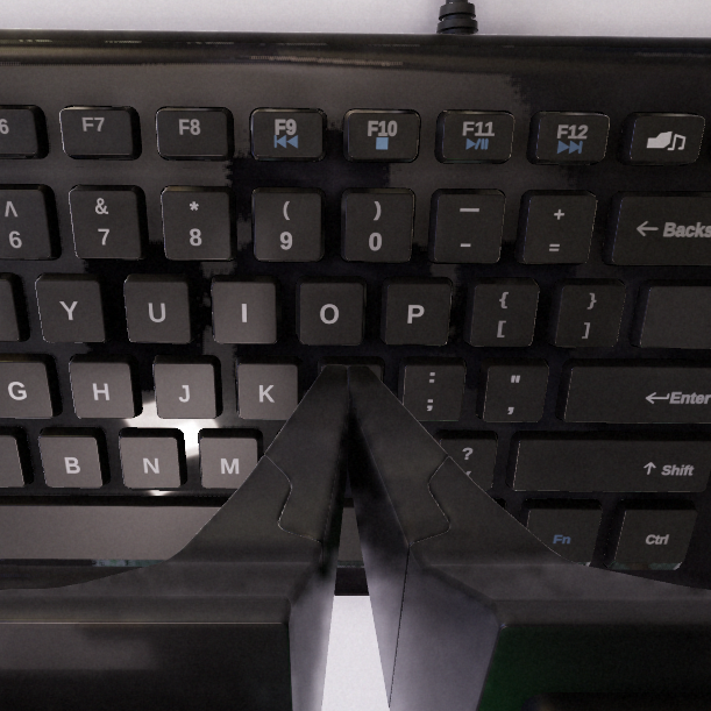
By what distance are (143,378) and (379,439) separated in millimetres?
69

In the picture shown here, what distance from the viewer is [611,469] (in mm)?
142

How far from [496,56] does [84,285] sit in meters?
0.097

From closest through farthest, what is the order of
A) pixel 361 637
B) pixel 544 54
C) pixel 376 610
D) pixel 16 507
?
pixel 376 610, pixel 544 54, pixel 16 507, pixel 361 637

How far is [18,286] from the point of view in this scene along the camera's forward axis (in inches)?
4.66

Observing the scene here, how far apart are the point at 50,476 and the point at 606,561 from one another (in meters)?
0.143

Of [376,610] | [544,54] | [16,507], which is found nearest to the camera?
[376,610]

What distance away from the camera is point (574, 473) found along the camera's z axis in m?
0.142

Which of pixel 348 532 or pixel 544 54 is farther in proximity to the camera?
pixel 348 532

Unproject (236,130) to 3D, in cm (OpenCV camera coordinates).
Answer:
(-2.4, -4.6, 11.2)

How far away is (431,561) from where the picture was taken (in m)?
0.062

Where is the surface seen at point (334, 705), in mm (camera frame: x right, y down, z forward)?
(-7, 107, 177)

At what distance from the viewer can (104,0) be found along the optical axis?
0.406 ft

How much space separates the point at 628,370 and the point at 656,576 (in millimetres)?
64

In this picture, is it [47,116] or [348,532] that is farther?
[348,532]

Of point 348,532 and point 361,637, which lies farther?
point 361,637

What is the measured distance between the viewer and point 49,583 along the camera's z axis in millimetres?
150

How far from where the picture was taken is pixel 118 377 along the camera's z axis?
0.125 metres

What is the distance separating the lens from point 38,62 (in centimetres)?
10.5

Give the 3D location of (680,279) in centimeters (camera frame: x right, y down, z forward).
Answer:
(7.1, -1.7, 12.9)

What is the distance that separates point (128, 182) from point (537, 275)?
90 millimetres

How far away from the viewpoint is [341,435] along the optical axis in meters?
0.087

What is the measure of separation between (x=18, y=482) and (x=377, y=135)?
11.6 centimetres
